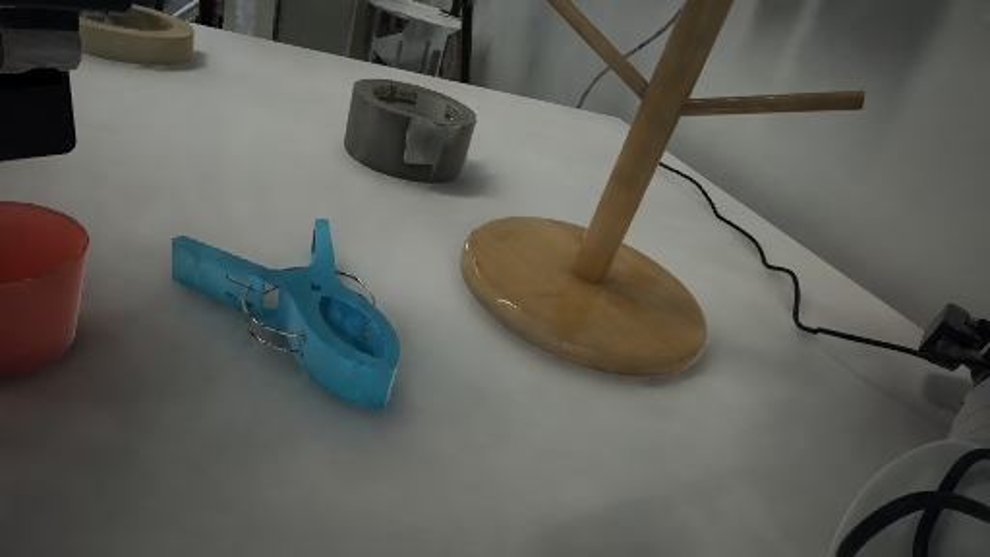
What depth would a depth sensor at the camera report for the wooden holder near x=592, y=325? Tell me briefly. The camera is 0.313 metres from the wooden holder near x=592, y=325.
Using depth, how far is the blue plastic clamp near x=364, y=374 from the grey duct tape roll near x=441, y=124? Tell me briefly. About 0.255 metres.
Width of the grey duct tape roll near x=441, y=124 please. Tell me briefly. 0.098 metres or so.
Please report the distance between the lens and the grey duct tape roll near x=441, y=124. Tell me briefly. Depth: 0.429 metres.
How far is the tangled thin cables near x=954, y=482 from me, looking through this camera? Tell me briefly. 0.187 metres from the camera.
